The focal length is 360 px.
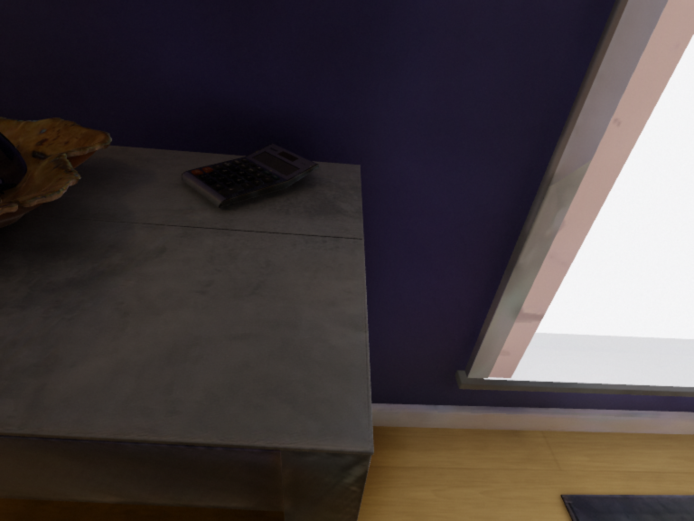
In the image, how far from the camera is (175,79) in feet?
1.726

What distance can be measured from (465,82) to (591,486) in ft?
3.374

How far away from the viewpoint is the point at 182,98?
21.29 inches

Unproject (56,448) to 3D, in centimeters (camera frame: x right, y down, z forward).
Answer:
(-15.9, 10.3, 19.9)

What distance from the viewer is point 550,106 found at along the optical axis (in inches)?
21.89

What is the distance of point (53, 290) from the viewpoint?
28.2 centimetres

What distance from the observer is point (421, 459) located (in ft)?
3.123

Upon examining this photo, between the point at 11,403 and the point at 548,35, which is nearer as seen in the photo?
the point at 11,403

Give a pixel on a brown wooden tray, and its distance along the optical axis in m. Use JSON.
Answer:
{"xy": [39, 148], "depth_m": 0.426}

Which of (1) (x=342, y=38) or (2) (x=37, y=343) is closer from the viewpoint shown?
(2) (x=37, y=343)

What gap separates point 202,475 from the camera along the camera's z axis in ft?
0.708

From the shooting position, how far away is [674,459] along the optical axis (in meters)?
1.003

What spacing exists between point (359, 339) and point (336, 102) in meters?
0.410

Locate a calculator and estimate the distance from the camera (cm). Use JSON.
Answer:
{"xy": [264, 163], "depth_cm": 49.1}

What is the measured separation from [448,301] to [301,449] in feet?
2.078

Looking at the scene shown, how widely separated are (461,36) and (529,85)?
0.128m

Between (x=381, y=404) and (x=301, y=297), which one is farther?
(x=381, y=404)

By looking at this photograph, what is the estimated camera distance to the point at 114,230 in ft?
1.179

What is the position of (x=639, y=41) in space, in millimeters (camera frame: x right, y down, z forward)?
(391, -293, 486)
